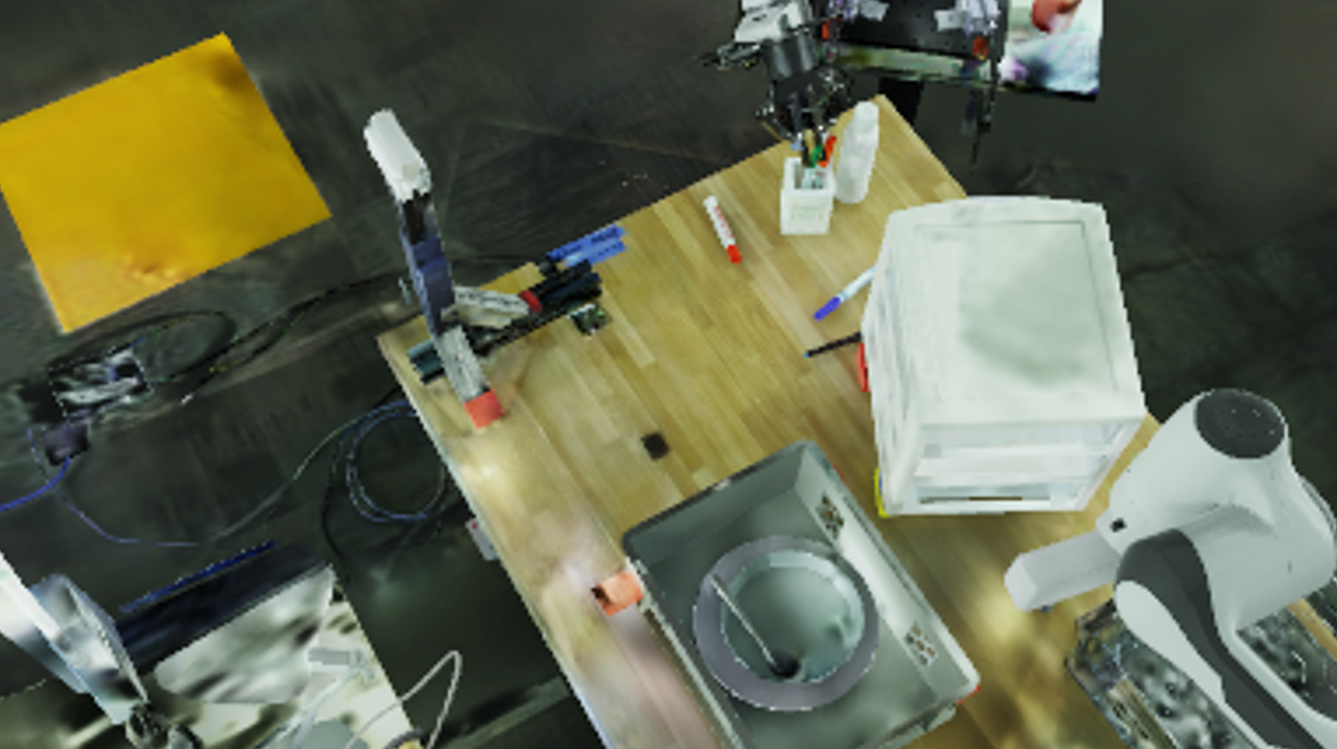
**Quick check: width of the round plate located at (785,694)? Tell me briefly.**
Probably around 0.24 m.

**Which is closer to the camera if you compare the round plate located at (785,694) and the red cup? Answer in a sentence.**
The round plate is closer to the camera.

